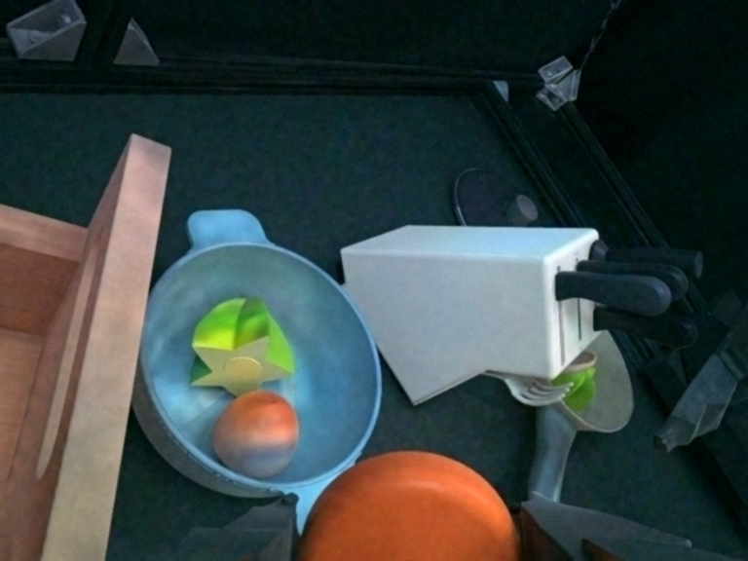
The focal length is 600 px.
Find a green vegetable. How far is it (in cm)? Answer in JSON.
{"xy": [233, 326], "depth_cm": 28.9}
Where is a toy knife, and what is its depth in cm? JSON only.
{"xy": [648, 297], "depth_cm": 26.6}
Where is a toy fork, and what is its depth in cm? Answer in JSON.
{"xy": [551, 392], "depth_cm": 32.3}
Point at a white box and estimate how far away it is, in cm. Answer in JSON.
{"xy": [466, 275], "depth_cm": 32.0}
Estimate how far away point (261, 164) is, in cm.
40.3
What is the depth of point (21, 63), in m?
0.306
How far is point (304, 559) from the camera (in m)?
0.093
